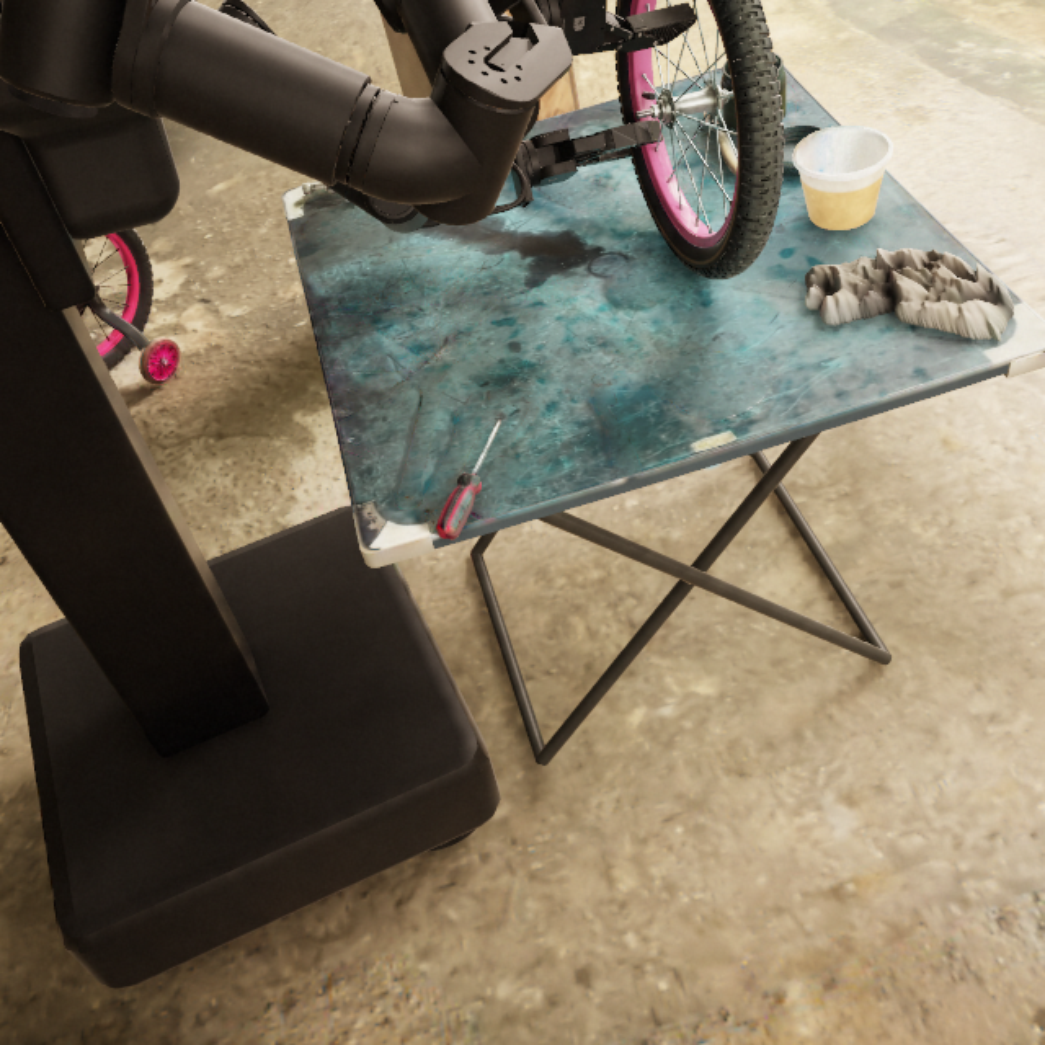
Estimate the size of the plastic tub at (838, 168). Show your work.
Real size ≈ 13.0 cm
Edge pixels: (842, 126), (842, 230)
Apparent size = 230 − 126 = 104 px
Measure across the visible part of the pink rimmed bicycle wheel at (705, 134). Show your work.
Real size ≈ 26.2 cm
Edge pixels: (693, 52), (728, 279)
Apparent size = √((728 − 693)² + (279 − 52)²) = 230 px
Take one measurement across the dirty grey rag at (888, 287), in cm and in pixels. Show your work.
Real size ≈ 22.5 cm
Edge pixels: (805, 279), (1012, 300)
Apparent size = √((1012 − 805)² + (300 − 279)²) = 208 px
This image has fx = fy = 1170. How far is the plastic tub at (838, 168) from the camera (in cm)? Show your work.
Distance = focal length × real size ÷ apparent size = 1170 × 13.0 ÷ 104 = 146.2 cm
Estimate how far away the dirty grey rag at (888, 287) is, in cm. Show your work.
Distance = focal length × real size ÷ apparent size = 1170 × 22.5 ÷ 208 = 126.6 cm
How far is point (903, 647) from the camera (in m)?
1.832
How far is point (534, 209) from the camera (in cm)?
159.7
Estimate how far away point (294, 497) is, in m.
2.322
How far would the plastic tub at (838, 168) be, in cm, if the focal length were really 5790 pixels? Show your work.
Distance = focal length × real size ÷ apparent size = 5790 × 13.0 ÷ 104 = 723.8 cm
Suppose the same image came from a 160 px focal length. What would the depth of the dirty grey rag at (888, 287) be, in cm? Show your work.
Distance = focal length × real size ÷ apparent size = 160 × 22.5 ÷ 208 = 17.3 cm
